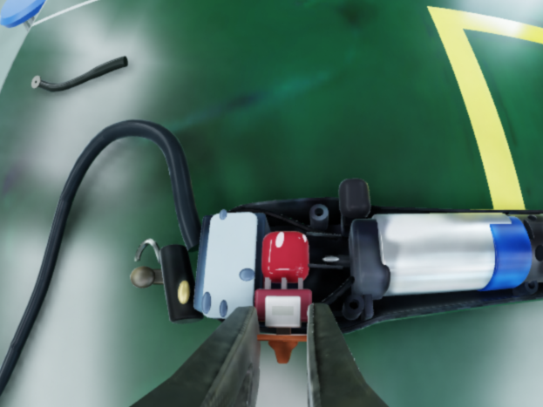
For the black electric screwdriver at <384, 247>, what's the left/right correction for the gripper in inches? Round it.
Looks like 1 in to the right.
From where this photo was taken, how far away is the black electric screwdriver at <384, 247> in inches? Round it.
Looks like 4 in.
